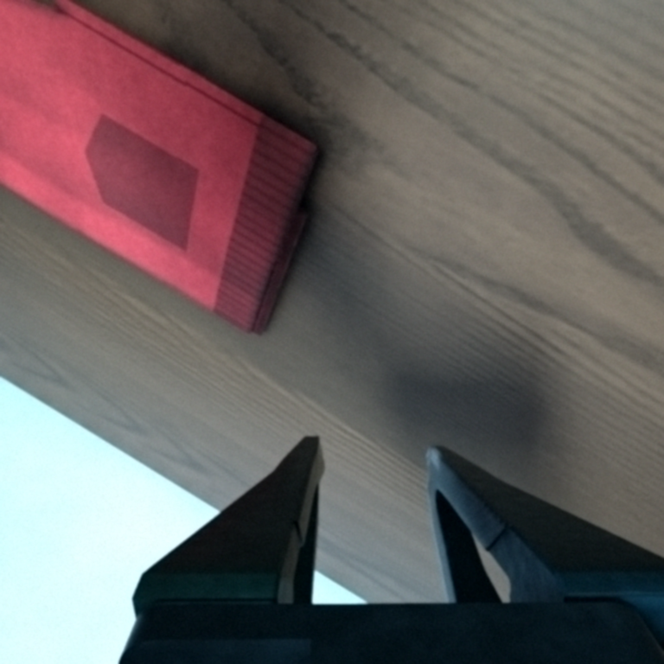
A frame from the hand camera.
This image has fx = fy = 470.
> what depth is the surface at [22, 399] at
Use centimetres. Roughly is fine.
66
> The red folded cloth located at [123, 169] further away than the surface at [67, 355]? Reply YES or NO.
NO.
> What is the depth value of the surface at [225, 228]? Use centimetres. Roughly is fine.
29
> More than 10 centimetres between the camera and the surface at [471, 18]? Reply YES or NO.
YES.
> At what distance from the camera does the surface at [590, 456] appear? Use centimetres. Roughly is fine.
31
> I want to know how far the surface at [590, 456] is from the red folded cloth located at [123, 169]. Use centimetres. Roughly is fine.
36
> How much distance separates the camera from the surface at [328, 213]? Use centimetres. Roughly is fine.
28
